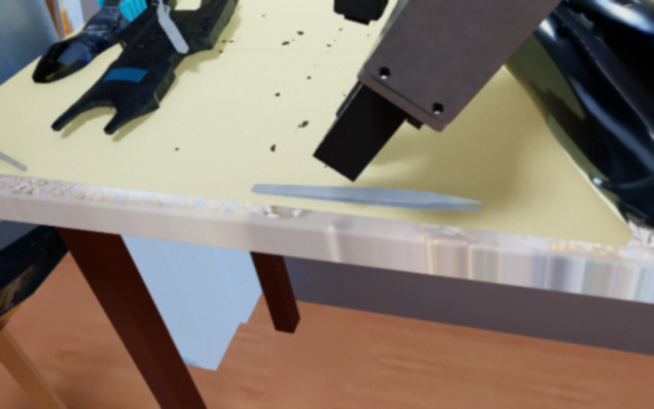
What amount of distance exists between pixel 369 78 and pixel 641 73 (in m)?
0.24

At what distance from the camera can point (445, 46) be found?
23.8 cm

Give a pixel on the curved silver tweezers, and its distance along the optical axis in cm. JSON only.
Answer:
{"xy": [165, 23], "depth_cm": 58.4}

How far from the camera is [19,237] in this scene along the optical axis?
85.6 centimetres

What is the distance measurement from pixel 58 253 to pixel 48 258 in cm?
1.9

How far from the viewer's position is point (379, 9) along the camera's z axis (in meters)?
0.30

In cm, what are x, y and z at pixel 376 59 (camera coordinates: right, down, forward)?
(2.0, -5.9, 25.1)

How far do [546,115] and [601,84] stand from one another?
49mm

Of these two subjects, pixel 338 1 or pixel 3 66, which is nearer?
pixel 338 1

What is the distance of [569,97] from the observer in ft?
1.33

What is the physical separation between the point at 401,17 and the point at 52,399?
0.95m

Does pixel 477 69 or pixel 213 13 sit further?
pixel 213 13

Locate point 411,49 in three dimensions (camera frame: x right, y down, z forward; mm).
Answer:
(33, -61, 243)

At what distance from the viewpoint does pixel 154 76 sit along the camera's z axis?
1.784 feet

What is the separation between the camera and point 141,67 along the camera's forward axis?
0.55 metres

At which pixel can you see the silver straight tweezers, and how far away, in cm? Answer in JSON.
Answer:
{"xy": [380, 198], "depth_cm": 38.9}

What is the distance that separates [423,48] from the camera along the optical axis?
0.792 feet

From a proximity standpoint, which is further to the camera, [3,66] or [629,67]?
[3,66]

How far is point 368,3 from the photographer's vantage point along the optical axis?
0.30m
